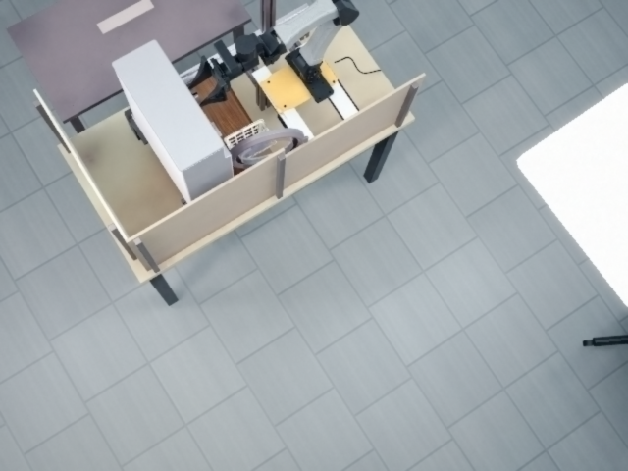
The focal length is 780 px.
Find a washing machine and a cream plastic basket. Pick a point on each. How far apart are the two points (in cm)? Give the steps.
Washing machine: at (171, 121), depth: about 214.2 cm
Cream plastic basket: at (246, 128), depth: about 260.0 cm
Gap across the image: about 17.4 cm
Depth gap = 260.0 - 214.2 = 45.8 cm
Distance = sqrt(gap across the image^2 + depth gap^2) = sqrt(17.4^2 + 45.8^2) = 49.0 cm
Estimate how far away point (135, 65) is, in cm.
217.6
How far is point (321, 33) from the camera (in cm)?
234.7
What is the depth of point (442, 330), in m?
3.411
